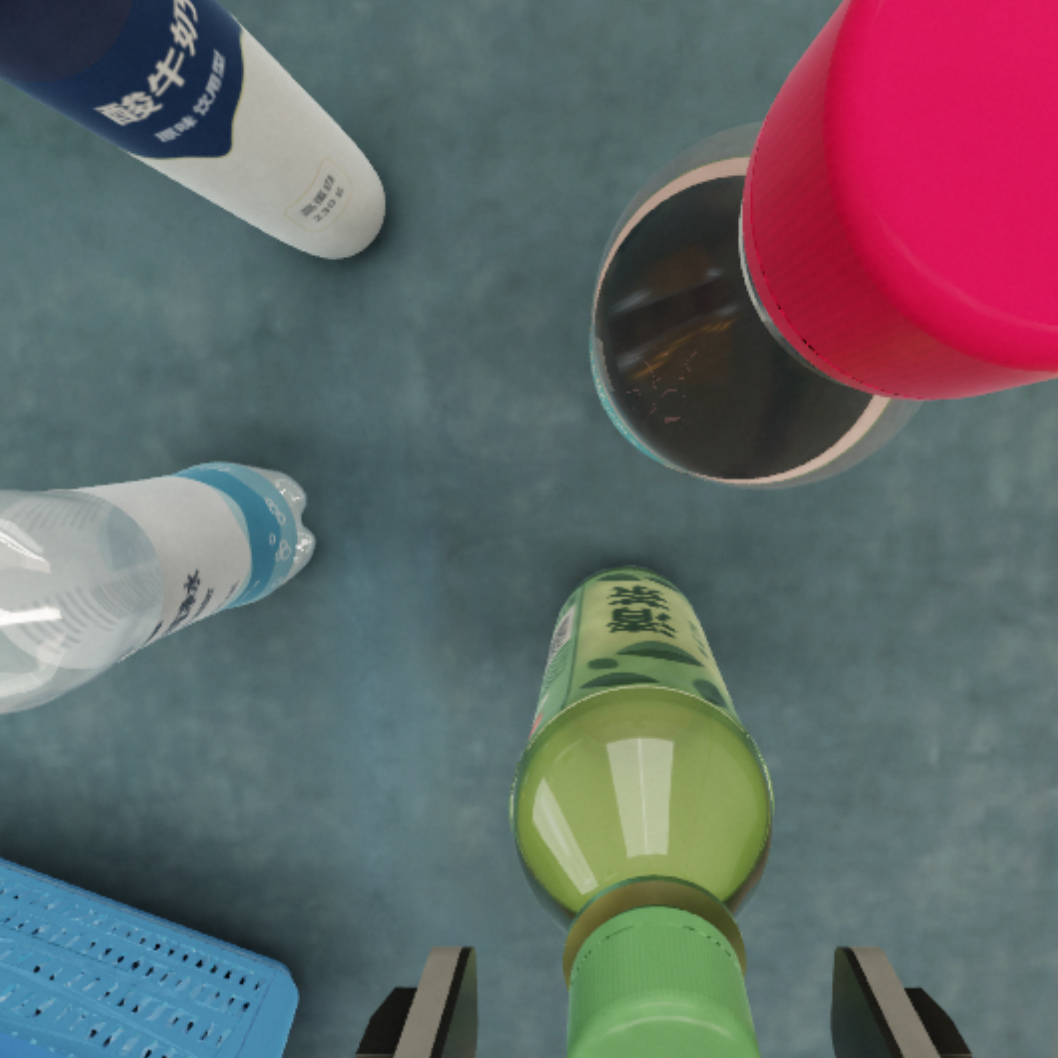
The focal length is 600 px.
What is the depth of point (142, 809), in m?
0.301
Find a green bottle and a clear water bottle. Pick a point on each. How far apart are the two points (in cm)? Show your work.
Green bottle: pixel (621, 749), depth ≈ 13.4 cm
Clear water bottle: pixel (68, 551), depth ≈ 15.5 cm
Offset in the image plane ≈ 14.9 cm
Depth offset = 15.5 − 13.4 = 2.1 cm
Straight-line distance = √(offset in the image plane² + depth offset²) = √(14.9² + 2.1²) = 15.0 cm
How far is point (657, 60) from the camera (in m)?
0.258
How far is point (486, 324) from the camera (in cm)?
27.2
